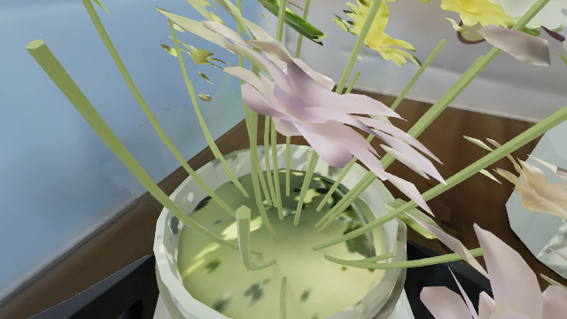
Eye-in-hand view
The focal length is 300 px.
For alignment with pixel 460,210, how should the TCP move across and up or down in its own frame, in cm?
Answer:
It's 13.1 centimetres right and 3.5 centimetres down in the gripper's frame.
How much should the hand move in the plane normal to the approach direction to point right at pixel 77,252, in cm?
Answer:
The in-plane displacement from the gripper axis to pixel 77,252 amounts to 12.4 centimetres left and 4.6 centimetres down.
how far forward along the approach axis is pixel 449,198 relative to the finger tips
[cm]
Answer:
Roughly 10.0 centimetres.
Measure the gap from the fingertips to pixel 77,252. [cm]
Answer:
My estimate: 14.8 centimetres.
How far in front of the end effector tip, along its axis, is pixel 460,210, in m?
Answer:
Roughly 0.088 metres.
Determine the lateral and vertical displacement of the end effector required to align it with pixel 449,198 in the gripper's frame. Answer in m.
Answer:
To line the gripper up with pixel 449,198 in its own frame, it should move 0.129 metres right and 0.032 metres down.
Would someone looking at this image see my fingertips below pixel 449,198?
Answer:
Yes.
